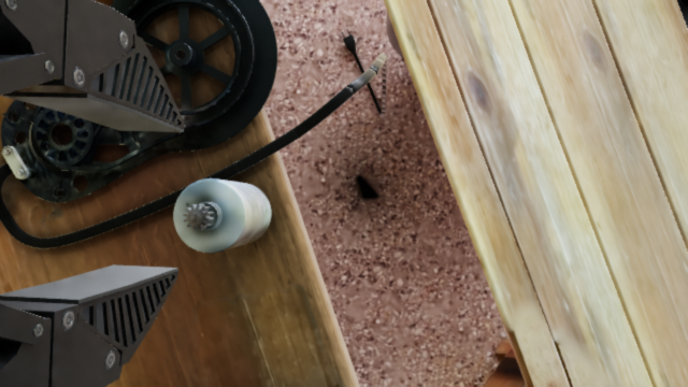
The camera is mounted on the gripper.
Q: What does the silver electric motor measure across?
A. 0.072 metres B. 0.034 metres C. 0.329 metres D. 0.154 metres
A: B
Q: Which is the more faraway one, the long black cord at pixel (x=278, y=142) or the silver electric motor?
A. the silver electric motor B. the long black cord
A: B
